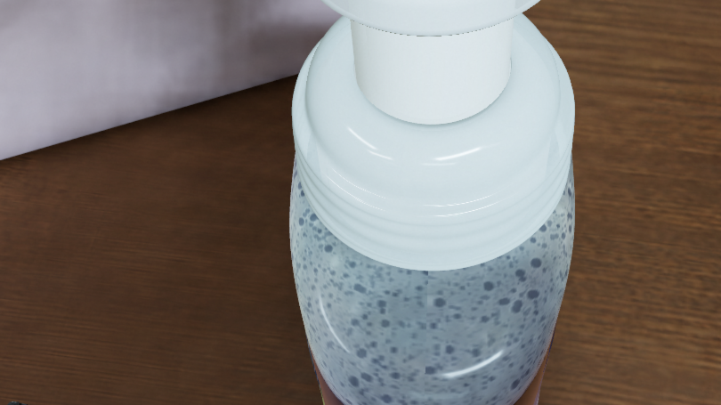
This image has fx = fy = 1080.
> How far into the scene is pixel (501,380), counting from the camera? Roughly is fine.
About 6 inches
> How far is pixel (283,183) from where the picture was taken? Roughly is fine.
About 12 inches
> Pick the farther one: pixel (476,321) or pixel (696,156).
Pixel (696,156)
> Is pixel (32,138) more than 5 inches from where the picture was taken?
Yes
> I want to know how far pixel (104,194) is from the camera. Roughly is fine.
About 12 inches
